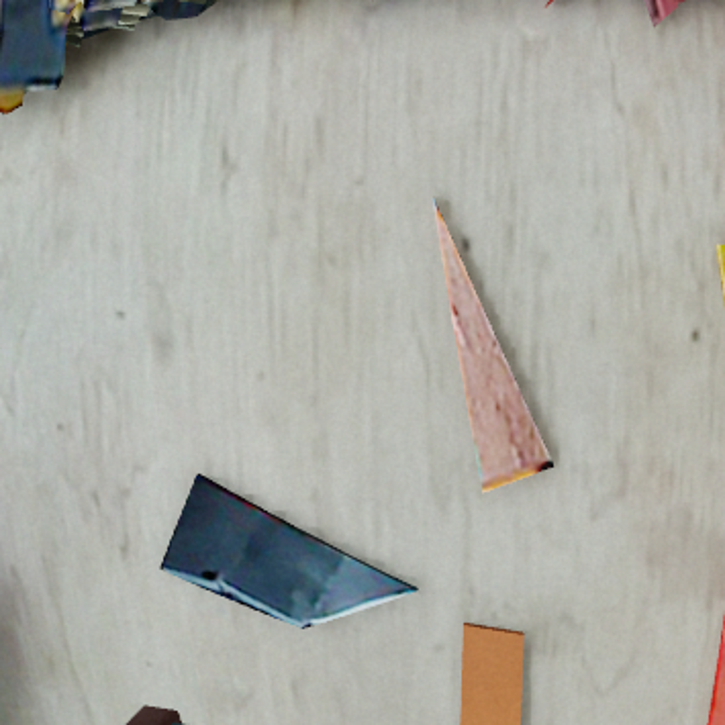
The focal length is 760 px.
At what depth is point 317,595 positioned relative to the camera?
19.6 centimetres

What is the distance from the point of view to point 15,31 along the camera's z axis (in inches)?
6.74

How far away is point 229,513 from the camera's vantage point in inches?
7.79

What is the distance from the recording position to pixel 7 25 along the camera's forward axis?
169 mm

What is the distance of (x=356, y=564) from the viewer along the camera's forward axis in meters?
0.192
